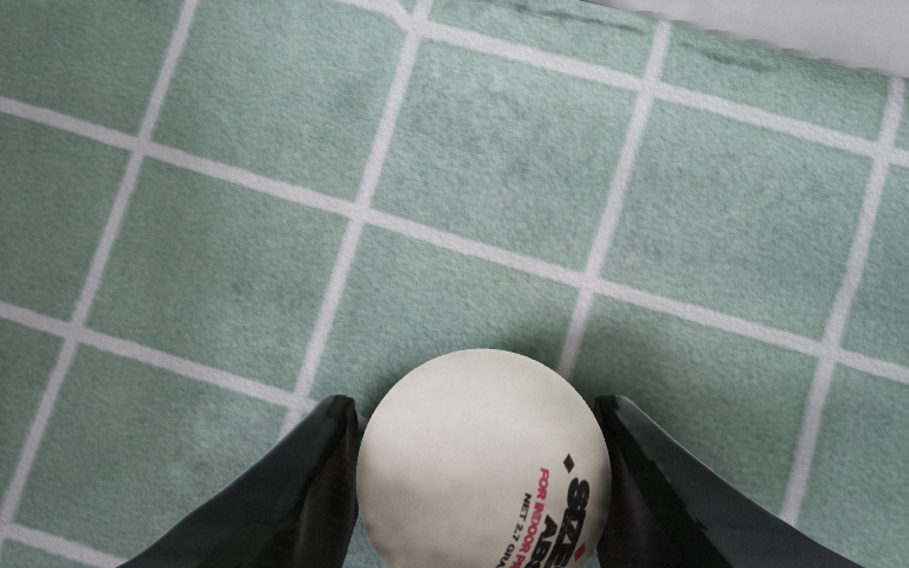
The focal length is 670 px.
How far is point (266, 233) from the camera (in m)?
0.135
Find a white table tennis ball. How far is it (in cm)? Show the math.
Pixel: (524, 438)
Edges: (357, 458), (609, 458)
Span in the image = 609 - 357 = 252 px
Real span ~ 3.7 cm
Depth = focal length * real span / span in the image = 670 * 3.7 / 252 = 9.8 cm
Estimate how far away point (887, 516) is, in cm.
12.6
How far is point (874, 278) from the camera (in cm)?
12.9
